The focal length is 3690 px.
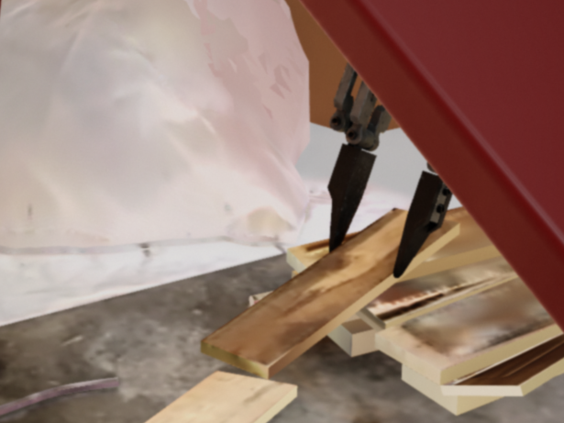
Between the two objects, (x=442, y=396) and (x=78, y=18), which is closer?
(x=442, y=396)

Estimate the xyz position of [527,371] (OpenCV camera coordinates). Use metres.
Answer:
(0.134, 0.087, 2.009)

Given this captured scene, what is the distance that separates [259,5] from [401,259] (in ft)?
1.063

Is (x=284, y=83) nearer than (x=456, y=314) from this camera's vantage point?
No

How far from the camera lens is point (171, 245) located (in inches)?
86.71

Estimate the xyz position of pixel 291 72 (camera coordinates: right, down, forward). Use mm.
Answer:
(6, -86, 2287)

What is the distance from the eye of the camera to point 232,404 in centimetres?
203.4

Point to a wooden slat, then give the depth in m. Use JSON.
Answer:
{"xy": [519, 321], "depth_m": 2.069}

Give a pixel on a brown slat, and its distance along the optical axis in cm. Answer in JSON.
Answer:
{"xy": [281, 338], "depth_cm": 195.1}

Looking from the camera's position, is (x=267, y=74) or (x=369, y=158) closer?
(x=369, y=158)

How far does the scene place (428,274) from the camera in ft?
6.928

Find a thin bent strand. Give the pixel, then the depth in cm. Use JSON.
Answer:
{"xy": [17, 404], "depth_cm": 203.6}

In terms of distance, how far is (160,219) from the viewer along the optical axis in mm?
2198

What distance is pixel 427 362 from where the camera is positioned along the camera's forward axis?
79.82 inches

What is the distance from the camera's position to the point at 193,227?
2.203 metres

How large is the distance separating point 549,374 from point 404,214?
134 mm

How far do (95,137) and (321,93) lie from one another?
0.618 ft

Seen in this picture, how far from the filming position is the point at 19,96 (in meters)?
2.208

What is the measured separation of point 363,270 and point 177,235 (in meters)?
0.217

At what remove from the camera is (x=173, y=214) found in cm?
220.1
